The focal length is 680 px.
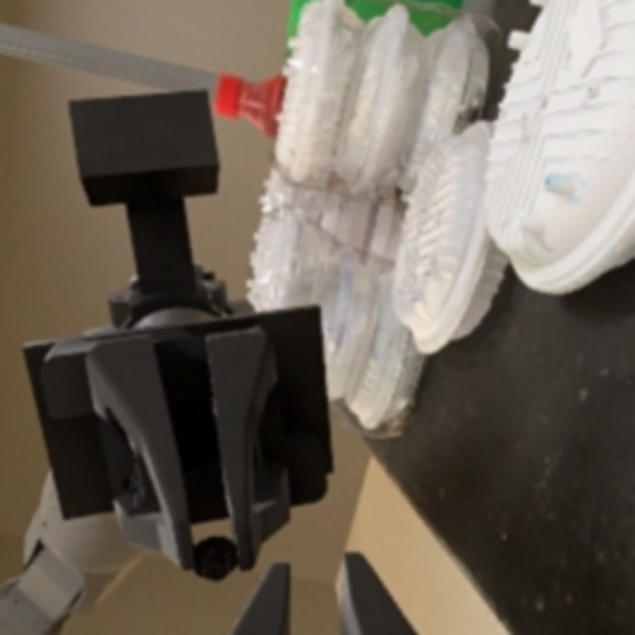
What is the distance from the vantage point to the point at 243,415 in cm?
17.7

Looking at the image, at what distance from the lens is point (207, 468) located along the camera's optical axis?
0.220 m

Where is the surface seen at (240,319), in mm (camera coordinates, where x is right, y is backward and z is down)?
(-28, -236, 3)

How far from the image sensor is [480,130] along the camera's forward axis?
503mm

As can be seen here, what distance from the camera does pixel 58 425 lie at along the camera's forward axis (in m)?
0.227

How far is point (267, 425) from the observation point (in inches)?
8.56

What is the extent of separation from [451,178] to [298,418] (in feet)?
0.927

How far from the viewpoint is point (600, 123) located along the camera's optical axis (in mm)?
284

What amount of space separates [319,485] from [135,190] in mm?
115

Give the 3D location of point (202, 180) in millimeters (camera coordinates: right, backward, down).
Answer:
(-38, -224, -41)

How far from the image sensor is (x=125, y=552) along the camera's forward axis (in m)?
0.506

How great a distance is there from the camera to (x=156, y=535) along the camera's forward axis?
0.579ft

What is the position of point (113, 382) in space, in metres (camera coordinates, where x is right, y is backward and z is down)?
(-0.057, -0.184, 0.019)

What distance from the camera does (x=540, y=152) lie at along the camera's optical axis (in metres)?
0.332

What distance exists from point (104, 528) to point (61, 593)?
8.53 inches
